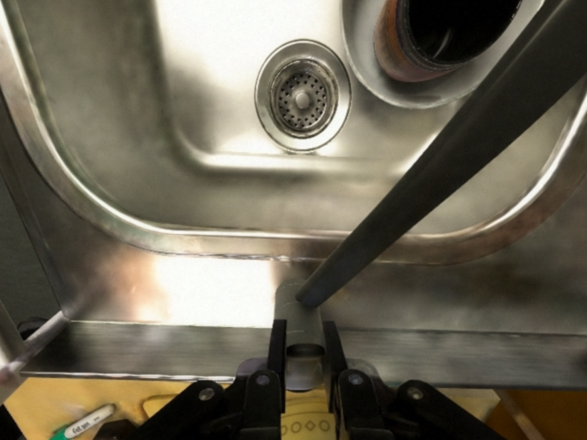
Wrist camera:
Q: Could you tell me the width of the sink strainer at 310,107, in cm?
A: Roughly 8.2 cm
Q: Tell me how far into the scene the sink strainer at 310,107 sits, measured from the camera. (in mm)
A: Roughly 350 mm
